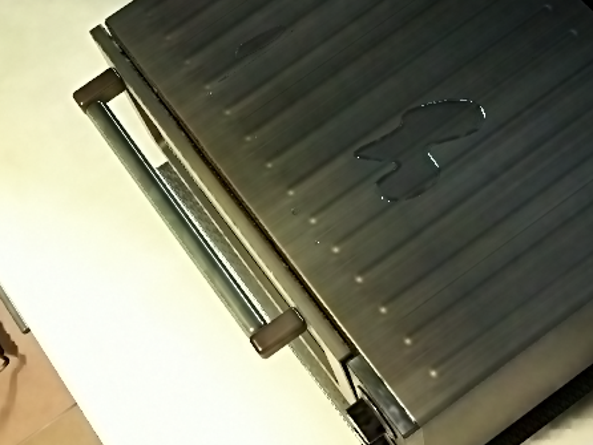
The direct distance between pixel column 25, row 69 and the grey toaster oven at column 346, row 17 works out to 465 mm.
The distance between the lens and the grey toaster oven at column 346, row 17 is 900 mm.
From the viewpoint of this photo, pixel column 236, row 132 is 875 mm away.
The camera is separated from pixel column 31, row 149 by 1192 mm.
